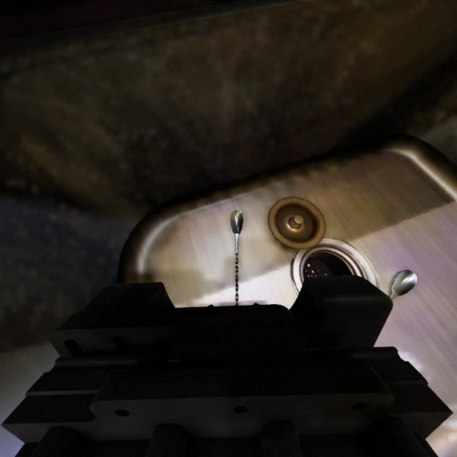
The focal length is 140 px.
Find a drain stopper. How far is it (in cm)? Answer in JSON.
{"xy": [294, 220], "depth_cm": 20.0}
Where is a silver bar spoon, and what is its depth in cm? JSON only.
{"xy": [237, 221], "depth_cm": 21.9}
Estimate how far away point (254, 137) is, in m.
0.17
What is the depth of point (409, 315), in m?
0.17
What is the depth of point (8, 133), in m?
0.09
